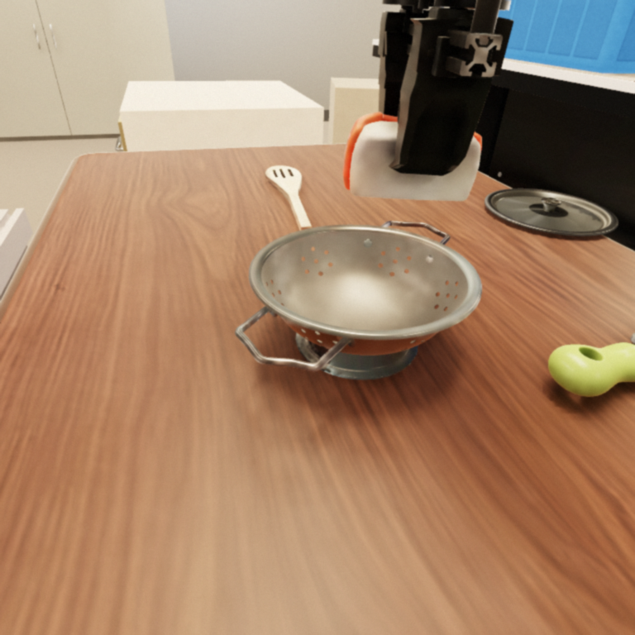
[request] Which is closer to where the photo was taken from, the slotted spatula seen at (576, 365) or the metal colander seen at (375, 315)?
[reply] slotted spatula
[request] distance camera the gray pot lid seen at (589, 222)
Report lengths in cm. Number only.
[reply] 34
[request] What's the as-the-crow-flies distance from the light slotted wooden spoon seen at (285, 184) to the gray pot lid seen at (589, 222), in cm? Number only.
[reply] 24
[request] Would the metal colander seen at (375, 315) make it through a 5.7 cm-wide passage? Answer yes or no.
[reply] no
[request] Please estimate how far the metal colander seen at (375, 315) lies from the slotted spatula seen at (576, 365). Report lengths in cm. Number only.
[reply] 9
